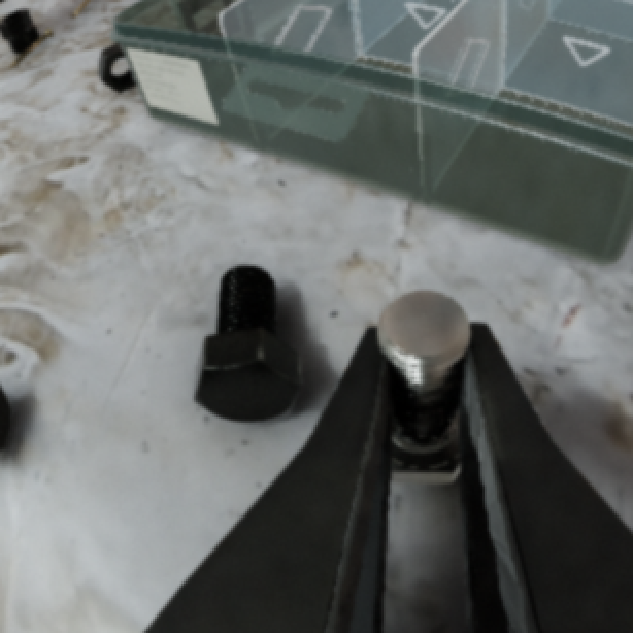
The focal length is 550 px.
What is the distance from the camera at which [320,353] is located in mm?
144

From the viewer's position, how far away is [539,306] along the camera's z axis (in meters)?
0.140

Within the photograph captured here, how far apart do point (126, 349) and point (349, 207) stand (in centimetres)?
8.2

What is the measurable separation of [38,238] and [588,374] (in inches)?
7.58

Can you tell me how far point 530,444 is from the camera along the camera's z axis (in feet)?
0.210

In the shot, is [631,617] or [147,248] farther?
[147,248]

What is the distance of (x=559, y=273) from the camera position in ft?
0.474

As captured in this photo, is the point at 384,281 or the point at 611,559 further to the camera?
the point at 384,281

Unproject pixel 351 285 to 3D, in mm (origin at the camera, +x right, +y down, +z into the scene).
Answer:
(10, -9, 155)

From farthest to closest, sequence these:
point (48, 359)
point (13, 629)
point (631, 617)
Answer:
point (48, 359)
point (13, 629)
point (631, 617)

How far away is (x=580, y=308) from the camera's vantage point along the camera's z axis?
5.39 inches

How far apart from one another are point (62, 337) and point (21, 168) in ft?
0.352

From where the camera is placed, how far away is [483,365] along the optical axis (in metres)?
0.081

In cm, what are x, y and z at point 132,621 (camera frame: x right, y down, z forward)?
(-4.6, 7.3, 11.3)

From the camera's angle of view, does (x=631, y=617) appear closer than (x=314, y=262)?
Yes

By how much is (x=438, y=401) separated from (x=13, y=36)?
35.3 centimetres

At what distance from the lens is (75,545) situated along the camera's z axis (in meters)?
0.125

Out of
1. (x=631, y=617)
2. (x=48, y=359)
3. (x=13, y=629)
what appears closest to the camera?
(x=631, y=617)

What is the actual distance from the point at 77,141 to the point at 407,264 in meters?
0.164

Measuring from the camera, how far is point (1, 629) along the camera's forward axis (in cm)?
11.4

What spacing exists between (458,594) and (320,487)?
65 millimetres

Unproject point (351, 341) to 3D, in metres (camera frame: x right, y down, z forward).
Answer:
(0.009, 0.007, 0.145)

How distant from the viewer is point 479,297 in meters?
0.145
